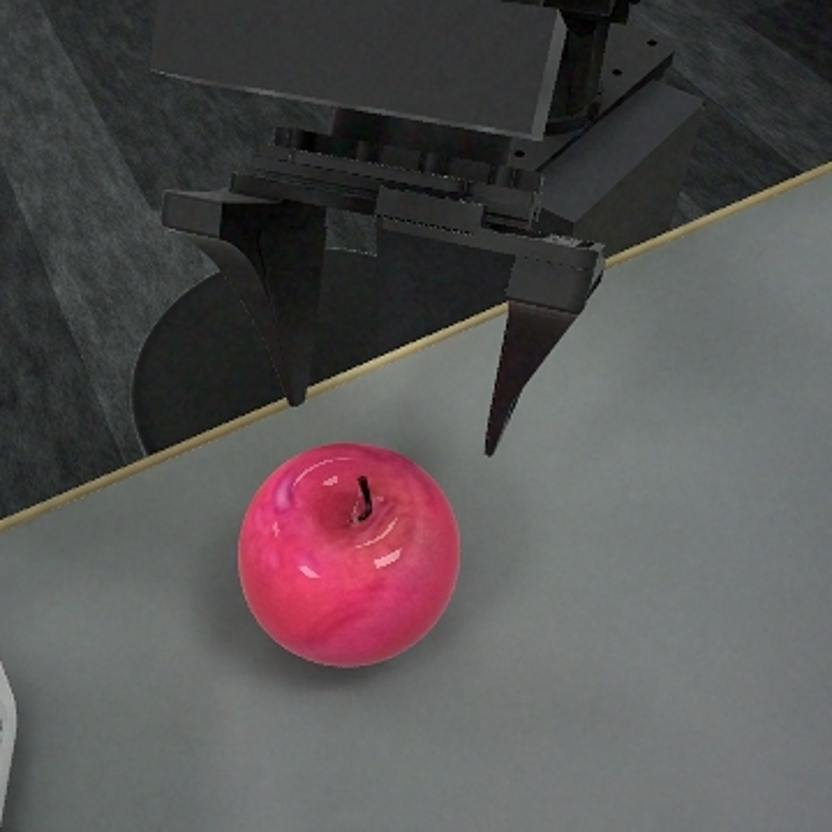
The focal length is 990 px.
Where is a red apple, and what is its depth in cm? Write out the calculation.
Location: (366, 588)
Edges: (348, 443), (348, 667)
Apparent size = 667 - 443 = 224 px
Actual size ~ 8.0 cm
Depth = focal length * actual size / apparent size = 990 * 8.0 / 224 = 35.4 cm
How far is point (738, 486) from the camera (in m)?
0.42
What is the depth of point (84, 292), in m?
1.64
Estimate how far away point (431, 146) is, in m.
0.28
